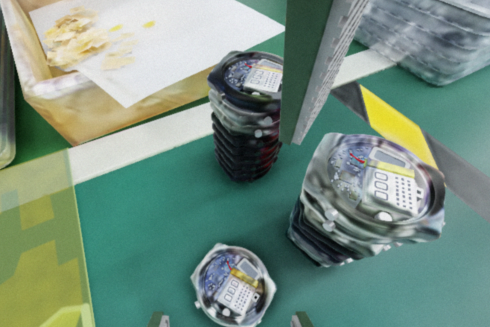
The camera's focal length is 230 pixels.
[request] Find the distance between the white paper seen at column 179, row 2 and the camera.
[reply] 24.6 cm
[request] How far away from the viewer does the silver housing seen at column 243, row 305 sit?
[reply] 12.9 cm
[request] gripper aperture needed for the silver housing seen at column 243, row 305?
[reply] 4.6 cm
